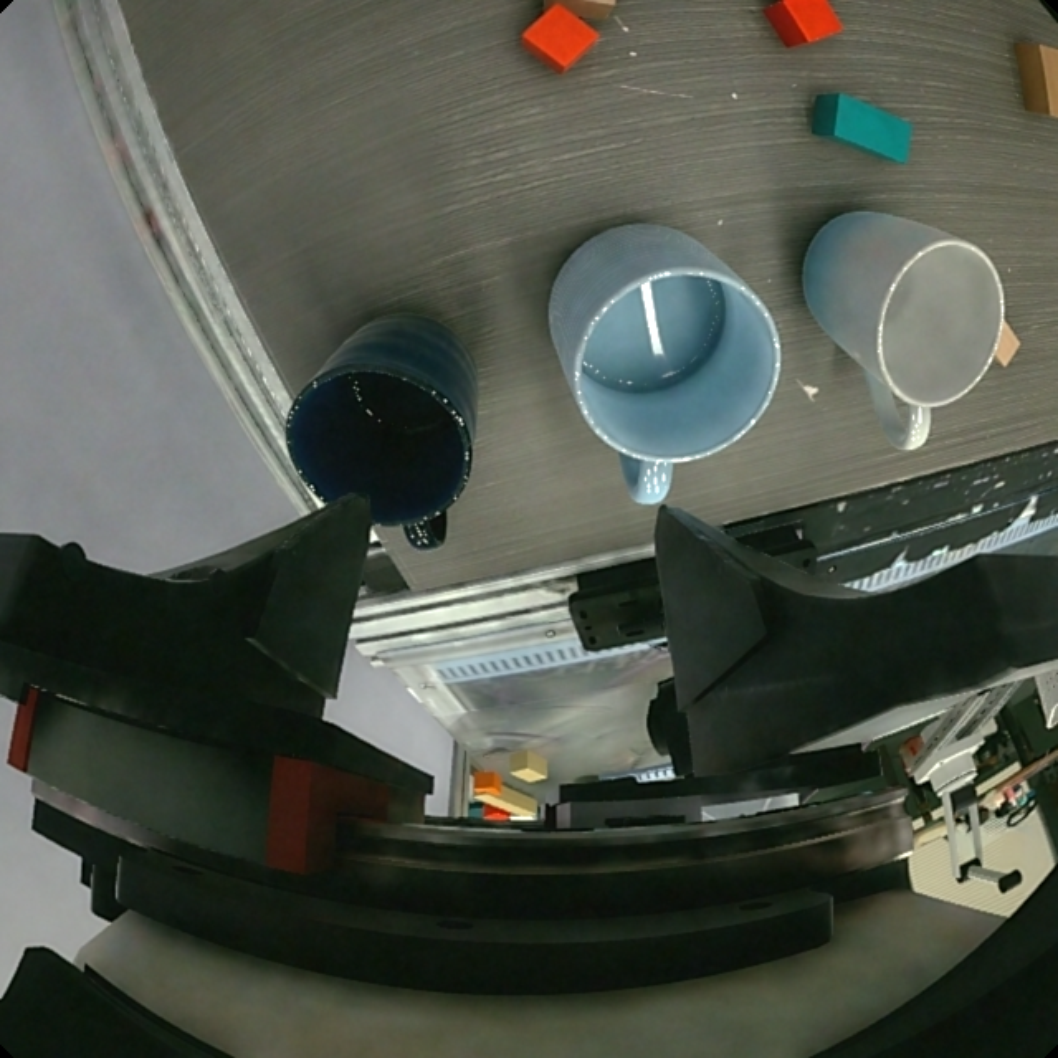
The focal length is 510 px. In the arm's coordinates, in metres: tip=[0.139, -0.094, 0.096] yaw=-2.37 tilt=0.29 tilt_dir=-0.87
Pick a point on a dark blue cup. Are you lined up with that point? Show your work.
Dark blue cup: at (379, 397)
Going straight down, the gripper lands at: (517, 317)
Offset right in the picture ≈ -0.082 m
Offset up in the picture ≈ -0.046 m
Picture right, in the arm's axes = (cos(yaw), sin(yaw)) = (cos(-2.37), sin(-2.37)) = (-0.717, -0.697)
Picture up, in the arm's axes = (-sin(yaw), cos(yaw)) = (0.697, -0.717)
Move = offset right × picture right + offset up × picture up = -0.082 × (-0.717, -0.697) + (-0.046) × (0.697, -0.717) = (0.027, 0.090) m
New position = tip + move = (0.139, -0.094) + (0.027, 0.090) = (0.166, -0.004) m
Distance to move = √(0.027² + 0.090²) = 0.094 m
Lined up (within 0.02 m)? 0.094 ≥ 0.02, so no
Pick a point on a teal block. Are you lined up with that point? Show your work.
Teal block: at (880, 139)
Going straight down, the gripper lands at: (517, 317)
Offset right in the picture ≈ 0.183 m
Offset up in the picture ≈ 0.134 m
Picture right, in the arm's axes = (cos(yaw), sin(yaw)) = (cos(-2.37), sin(-2.37)) = (-0.717, -0.697)
Picture up, in the arm's axes = (-sin(yaw), cos(yaw)) = (0.697, -0.717)
Move = offset right × picture right + offset up × picture up = 0.183 × (-0.717, -0.697) + 0.134 × (0.697, -0.717) = (-0.038, -0.224) m
New position = tip + move = (0.139, -0.094) + (-0.038, -0.224) = (0.101, -0.318) m
Distance to move = √((-0.038)² + (-0.224)²) = 0.227 m
Lined up (within 0.02 m)? 0.227 ≥ 0.02, so no
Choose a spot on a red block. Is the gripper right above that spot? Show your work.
Red block: at (794, 32)
Going straight down, the gripper lands at: (517, 317)
Offset right in the picture ≈ 0.130 m
Offset up in the picture ≈ 0.179 m
Picture right, in the arm's axes = (cos(yaw), sin(yaw)) = (cos(-2.37), sin(-2.37)) = (-0.717, -0.697)
Picture up, in the arm's axes = (-sin(yaw), cos(yaw)) = (0.697, -0.717)
Move = offset right × picture right + offset up × picture up = 0.130 × (-0.717, -0.697) + 0.179 × (0.697, -0.717) = (0.032, -0.219) m
New position = tip + move = (0.139, -0.094) + (0.032, -0.219) = (0.171, -0.313) m
Distance to move = √(0.032² + (-0.219)²) = 0.221 m
Lined up (within 0.02 m)? 0.221 ≥ 0.02, so no
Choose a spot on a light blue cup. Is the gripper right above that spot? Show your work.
Light blue cup: at (698, 334)
Going straight down, the gripper lands at: (517, 317)
Offset right in the picture ≈ 0.102 m
Offset up in the picture ≈ -0.001 m
Picture right, in the arm's axes = (cos(yaw), sin(yaw)) = (cos(-2.37), sin(-2.37)) = (-0.717, -0.697)
Picture up, in the arm's axes = (-sin(yaw), cos(yaw)) = (0.697, -0.717)
Move = offset right × picture right + offset up × picture up = 0.102 × (-0.717, -0.697) + (-0.001) × (0.697, -0.717) = (-0.074, -0.070) m
New position = tip + move = (0.139, -0.094) + (-0.074, -0.070) = (0.065, -0.164) m
Distance to move = √((-0.074)² + (-0.070)²) = 0.102 m
Lined up (within 0.02 m)? 0.102 ≥ 0.02, so no
